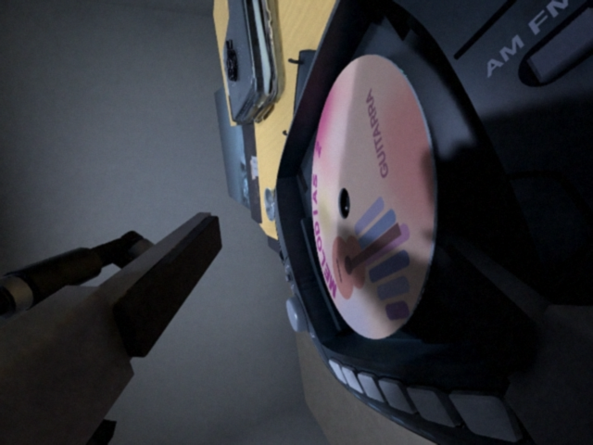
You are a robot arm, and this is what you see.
**Judging by depth only, is the black coiled cable located at (233, 72) nearer to the viewer than the cd located at (372, 126)?**
No.

**Please compute the straight-line distance between the point at (447, 95) and the small laptop located at (248, 50). (in mm) Reply in plain English.**
I get 503 mm.

**depth from camera for the small laptop located at (248, 50)
(in mm) Reply in plain English.**
Maybe 473 mm.

**Can you tell how far the point at (346, 351) is from the camera in mm? Reply in plain English.**
It's 130 mm away.

**which one is more distant the point at (447, 95) or the point at (145, 294)
Reply in plain English.**
The point at (447, 95) lies farther out.

**Camera-to-point at (559, 167) range in mm? Reply in plain English.**
It's about 41 mm away.

**Of the point at (569, 406) and the point at (452, 246), which one is farther from the camera? Reply in plain English.**
Looks like the point at (452, 246).

